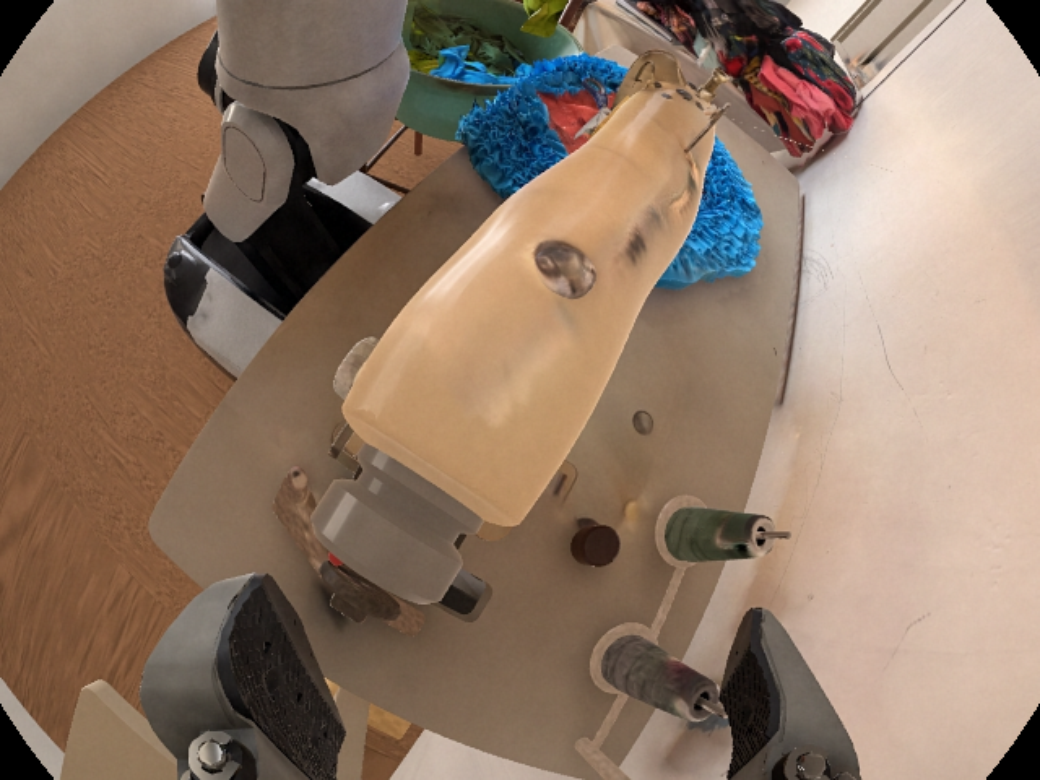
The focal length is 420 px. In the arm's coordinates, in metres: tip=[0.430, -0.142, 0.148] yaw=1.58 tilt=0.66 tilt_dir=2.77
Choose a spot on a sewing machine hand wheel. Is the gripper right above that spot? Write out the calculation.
Sewing machine hand wheel: pixel (405, 514)
Where the gripper would land: (463, 564)
Error right in the image ≈ -0.028 m
Error up in the image ≈ 0.023 m
Image right, in the arm's axes = (cos(yaw), sin(yaw)) = (cos(1.58), sin(1.58)) = (-0.009, 1.000)
Image up, in the arm's axes = (-sin(yaw), cos(yaw)) = (-1.000, -0.009)
Move = error right × image right + error up × image up = -0.028 × (-0.009, 1.000) + 0.023 × (-1.000, -0.009) = (-0.023, -0.028) m
New position = tip + move = (0.430, -0.142) + (-0.023, -0.028) = (0.407, -0.170) m
Distance to move = √((-0.023)² + (-0.028)²) = 0.036 m
Lined up (within 0.02 m)? 0.036 ≥ 0.02, so no
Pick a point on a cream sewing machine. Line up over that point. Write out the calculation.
Cream sewing machine: pixel (424, 400)
Where the gripper would land: (463, 564)
Error right in the image ≈ -0.022 m
Error up in the image ≈ 0.066 m
Image right, in the arm's axes = (cos(yaw), sin(yaw)) = (cos(1.58), sin(1.58)) = (-0.009, 1.000)
Image up, in the arm's axes = (-sin(yaw), cos(yaw)) = (-1.000, -0.009)
Move = error right × image right + error up × image up = -0.022 × (-0.009, 1.000) + 0.066 × (-1.000, -0.009) = (-0.066, -0.023) m
New position = tip + move = (0.430, -0.142) + (-0.066, -0.023) = (0.364, -0.165) m
Distance to move = √((-0.066)² + (-0.023)²) = 0.070 m
Lined up before moving (within 0.02 m)? 0.070 ≥ 0.02, so no
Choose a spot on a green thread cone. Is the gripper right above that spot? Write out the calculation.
Green thread cone: pixel (725, 527)
Where the gripper would land: (463, 564)
Error right in the image ≈ 0.227 m
Error up in the image ≈ 0.003 m
Image right, in the arm's axes = (cos(yaw), sin(yaw)) = (cos(1.58), sin(1.58)) = (-0.009, 1.000)
Image up, in the arm's axes = (-sin(yaw), cos(yaw)) = (-1.000, -0.009)
Move = error right × image right + error up × image up = 0.227 × (-0.009, 1.000) + 0.003 × (-1.000, -0.009) = (-0.005, 0.227) m
New position = tip + move = (0.430, -0.142) + (-0.005, 0.227) = (0.425, 0.085) m
Distance to move = √((-0.005)² + 0.227²) = 0.227 m
Lined up (within 0.02 m)? 0.227 ≥ 0.02, so no
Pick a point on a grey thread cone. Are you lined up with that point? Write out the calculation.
Grey thread cone: pixel (642, 667)
Where the gripper would land: (463, 564)
Error right in the image ≈ 0.157 m
Error up in the image ≈ -0.111 m
Image right, in the arm's axes = (cos(yaw), sin(yaw)) = (cos(1.58), sin(1.58)) = (-0.009, 1.000)
Image up, in the arm's axes = (-sin(yaw), cos(yaw)) = (-1.000, -0.009)
Move = error right × image right + error up × image up = 0.157 × (-0.009, 1.000) + (-0.111) × (-1.000, -0.009) = (0.110, 0.158) m
New position = tip + move = (0.430, -0.142) + (0.110, 0.158) = (0.540, 0.016) m
Distance to move = √(0.110² + 0.158²) = 0.193 m
Lined up (within 0.02 m)? 0.193 ≥ 0.02, so no
